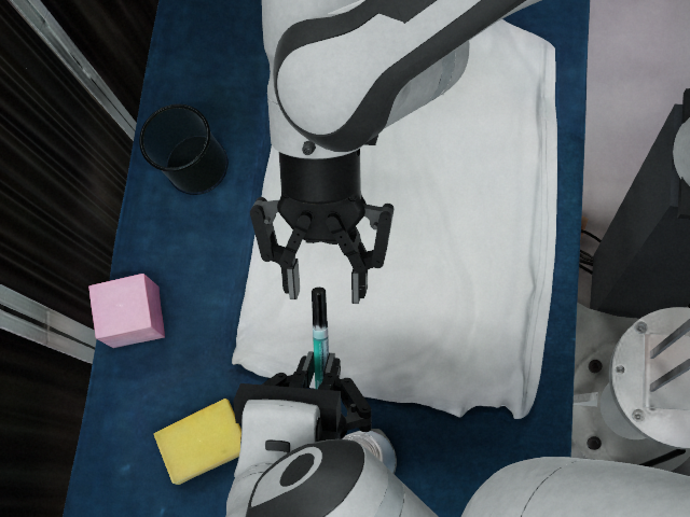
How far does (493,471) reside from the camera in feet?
3.532

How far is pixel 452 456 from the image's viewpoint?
1.087 metres

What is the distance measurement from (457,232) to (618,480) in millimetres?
728

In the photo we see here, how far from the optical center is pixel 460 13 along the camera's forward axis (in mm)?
580

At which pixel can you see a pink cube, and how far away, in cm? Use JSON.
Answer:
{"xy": [127, 307], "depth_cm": 111.1}

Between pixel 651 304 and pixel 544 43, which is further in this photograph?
pixel 651 304

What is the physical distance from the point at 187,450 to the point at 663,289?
856 millimetres

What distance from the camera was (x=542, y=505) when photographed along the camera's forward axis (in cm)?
44.8

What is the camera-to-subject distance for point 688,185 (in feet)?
3.700

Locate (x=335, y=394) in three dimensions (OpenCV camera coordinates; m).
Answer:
(-0.008, 0.118, 0.790)

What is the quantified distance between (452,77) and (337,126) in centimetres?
12.9

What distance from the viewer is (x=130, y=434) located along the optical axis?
44.86 inches

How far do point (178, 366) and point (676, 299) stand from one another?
893 millimetres

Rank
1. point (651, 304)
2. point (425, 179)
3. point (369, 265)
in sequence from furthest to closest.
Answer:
point (651, 304) > point (425, 179) > point (369, 265)

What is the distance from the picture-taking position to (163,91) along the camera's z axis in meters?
1.261

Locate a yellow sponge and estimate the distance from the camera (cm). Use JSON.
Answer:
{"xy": [183, 446], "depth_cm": 109.8}

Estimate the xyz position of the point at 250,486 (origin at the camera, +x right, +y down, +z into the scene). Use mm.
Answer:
(-78, 188, 751)

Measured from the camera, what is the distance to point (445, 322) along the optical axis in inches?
44.21

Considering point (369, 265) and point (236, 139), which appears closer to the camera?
point (369, 265)
